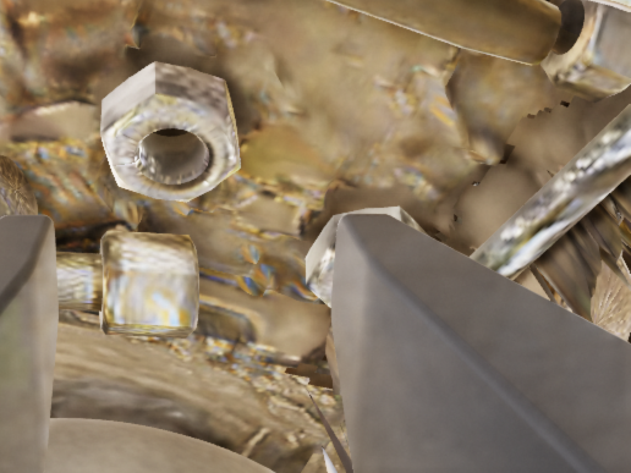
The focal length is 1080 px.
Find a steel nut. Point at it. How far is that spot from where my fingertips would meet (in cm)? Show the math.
Where the fingertips would meet: at (194, 273), depth ≈ 9.3 cm
Steel nut: at (122, 138), depth ≈ 11.4 cm
Forward = object depth - fingertip depth = 11.4 - 9.3 = 2.1 cm
Right of the fingertips ≈ -0.7 cm
Down from the fingertips ≈ -1.3 cm
Total distance = sqrt(forward^2 + right^2 + down^2) = sqrt(2.1^2 + (-0.7)^2 + (-1.3)^2) = 2.6 cm
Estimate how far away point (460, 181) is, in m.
0.132
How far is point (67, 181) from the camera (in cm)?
13.0
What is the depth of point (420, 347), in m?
0.067
